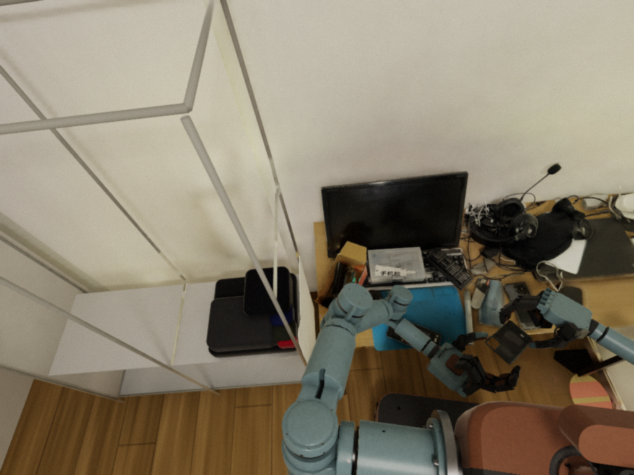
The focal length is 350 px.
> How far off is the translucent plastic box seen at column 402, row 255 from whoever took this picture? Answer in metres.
1.22 m
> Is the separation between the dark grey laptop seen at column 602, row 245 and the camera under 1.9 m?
Yep
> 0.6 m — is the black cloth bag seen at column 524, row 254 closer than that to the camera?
Nope
